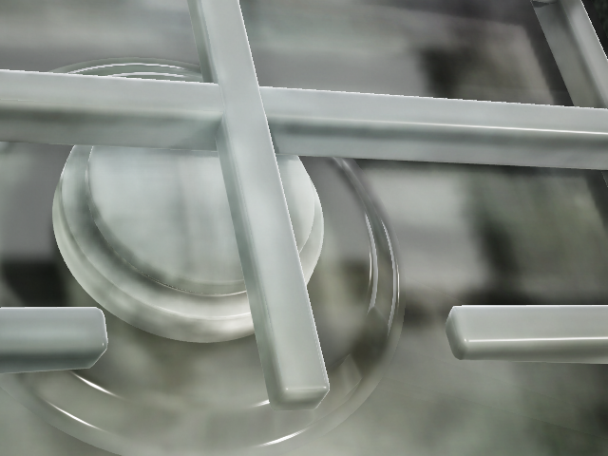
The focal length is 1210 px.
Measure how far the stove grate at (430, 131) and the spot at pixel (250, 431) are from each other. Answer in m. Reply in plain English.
I'd say 0.085 m.
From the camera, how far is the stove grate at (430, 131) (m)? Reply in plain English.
I'd say 0.298 m.
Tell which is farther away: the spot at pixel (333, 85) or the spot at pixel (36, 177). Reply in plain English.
That's the spot at pixel (333, 85).
